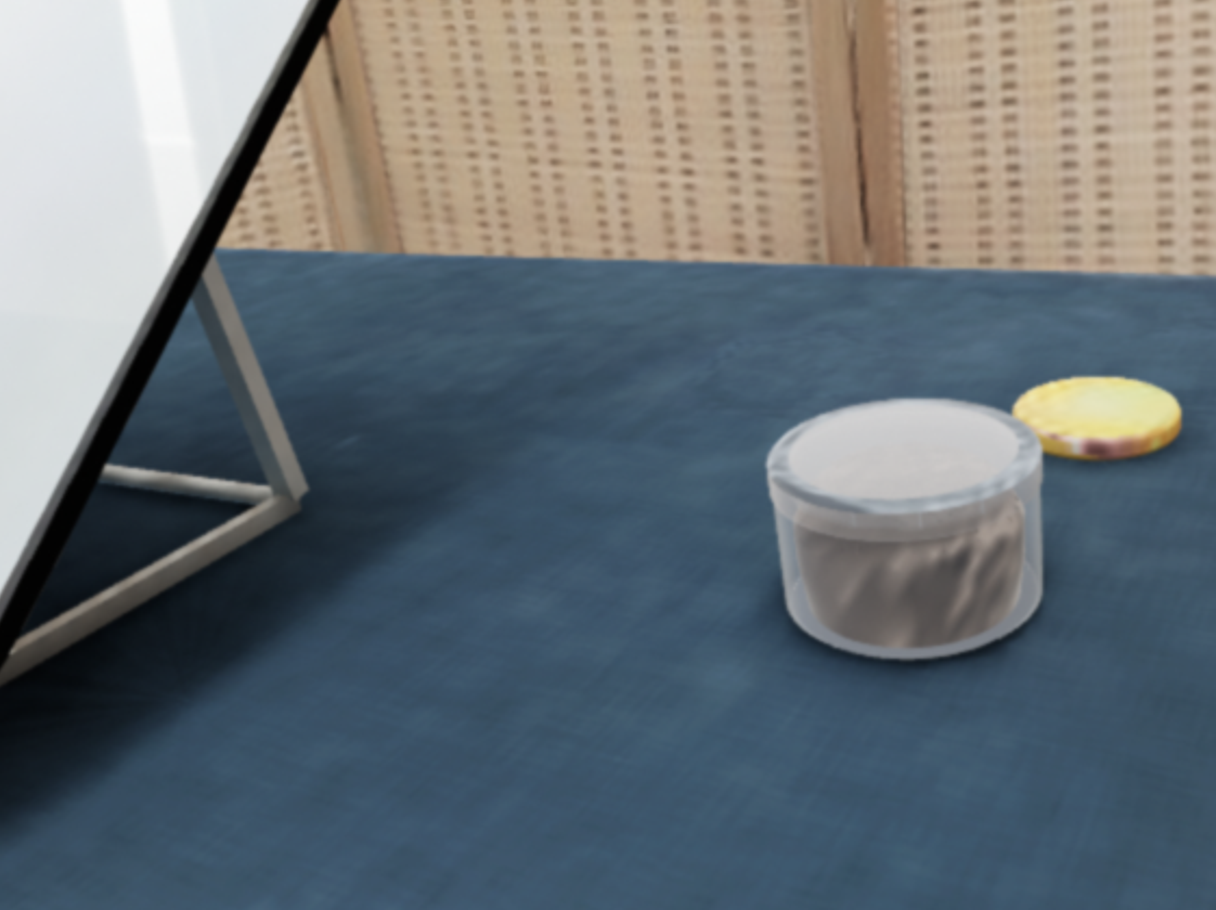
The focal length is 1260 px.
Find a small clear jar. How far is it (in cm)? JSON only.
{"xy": [935, 605], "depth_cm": 26.1}
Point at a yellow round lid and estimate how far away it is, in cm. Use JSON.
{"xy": [1080, 421], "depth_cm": 36.0}
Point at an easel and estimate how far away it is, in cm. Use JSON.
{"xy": [81, 620], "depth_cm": 31.1}
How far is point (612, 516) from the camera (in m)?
0.349
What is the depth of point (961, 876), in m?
0.207
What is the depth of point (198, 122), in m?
0.285
